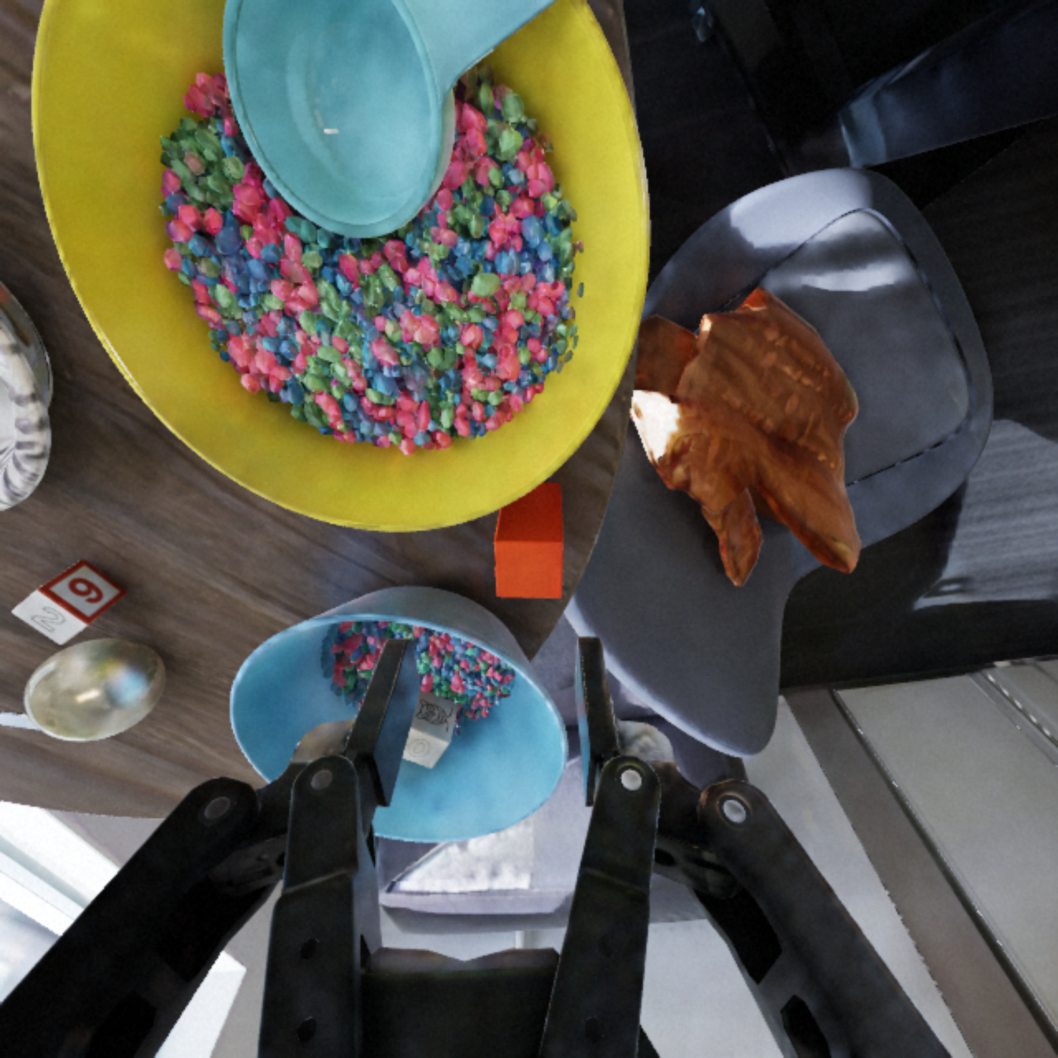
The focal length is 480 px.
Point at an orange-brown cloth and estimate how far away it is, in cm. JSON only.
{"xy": [752, 419], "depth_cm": 73.0}
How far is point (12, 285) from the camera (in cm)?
20.9
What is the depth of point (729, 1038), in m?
1.045
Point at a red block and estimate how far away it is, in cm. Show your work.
Pixel: (536, 559)
Edge pixels: (494, 540), (563, 540)
Apparent size = 563 - 494 = 69 px
Actual size: about 2.8 cm
Depth = focal length * actual size / apparent size = 480 * 2.8 / 69 = 19.5 cm
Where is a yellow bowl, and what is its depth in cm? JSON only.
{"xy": [138, 81], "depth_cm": 13.7}
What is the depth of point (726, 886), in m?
0.092
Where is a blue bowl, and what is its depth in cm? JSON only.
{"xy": [276, 678], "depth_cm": 26.2}
